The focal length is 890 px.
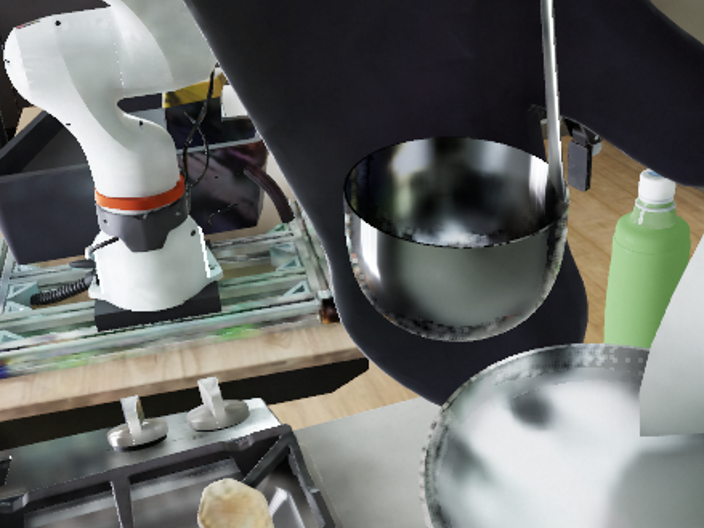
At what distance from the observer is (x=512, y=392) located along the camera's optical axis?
0.593 ft

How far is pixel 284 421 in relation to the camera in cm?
226.8

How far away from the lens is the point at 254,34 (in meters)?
0.312

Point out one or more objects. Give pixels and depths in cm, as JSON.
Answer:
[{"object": "range knob", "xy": [207, 418], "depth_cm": 78.5}, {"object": "wooden spoon", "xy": [250, 525], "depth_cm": 64.1}]

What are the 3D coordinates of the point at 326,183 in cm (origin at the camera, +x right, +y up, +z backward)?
(-0.9, 2.9, -32.9)

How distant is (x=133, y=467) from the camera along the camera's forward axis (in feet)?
2.358

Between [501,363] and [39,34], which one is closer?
[501,363]

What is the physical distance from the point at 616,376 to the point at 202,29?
20.7 cm

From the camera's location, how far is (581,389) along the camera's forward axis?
0.184m

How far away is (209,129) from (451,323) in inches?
49.55

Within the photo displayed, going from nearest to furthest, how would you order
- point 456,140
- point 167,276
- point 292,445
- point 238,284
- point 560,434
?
point 560,434 → point 456,140 → point 292,445 → point 167,276 → point 238,284

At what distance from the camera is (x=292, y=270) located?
4.413 feet

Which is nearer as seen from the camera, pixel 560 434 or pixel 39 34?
pixel 560 434

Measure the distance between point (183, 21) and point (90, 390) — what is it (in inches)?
19.03

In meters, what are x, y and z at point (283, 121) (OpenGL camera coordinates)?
(-0.025, 0.051, -0.324)

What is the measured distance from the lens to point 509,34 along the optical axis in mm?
282

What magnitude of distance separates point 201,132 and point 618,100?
1133 mm

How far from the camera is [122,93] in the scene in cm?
110.7
